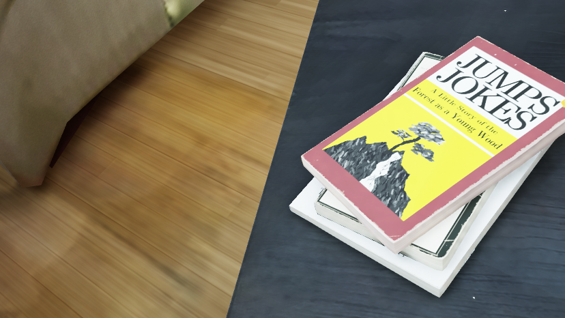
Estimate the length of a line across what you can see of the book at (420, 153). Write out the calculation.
Physical size ≈ 18.4 cm
Edge pixels: (345, 207), (539, 69)
Apparent size = √((539 − 345)² + (207 − 69)²) = 238 px
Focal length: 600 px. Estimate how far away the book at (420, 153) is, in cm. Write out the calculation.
Depth = focal length × physical size / apparent size = 600 × 18.4 / 238 = 46.4 cm
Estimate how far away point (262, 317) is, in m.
0.440
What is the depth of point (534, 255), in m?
0.413
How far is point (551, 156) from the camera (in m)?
0.456
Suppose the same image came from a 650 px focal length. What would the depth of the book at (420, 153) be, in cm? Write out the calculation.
Depth = focal length × physical size / apparent size = 650 × 18.4 / 238 = 50.3 cm
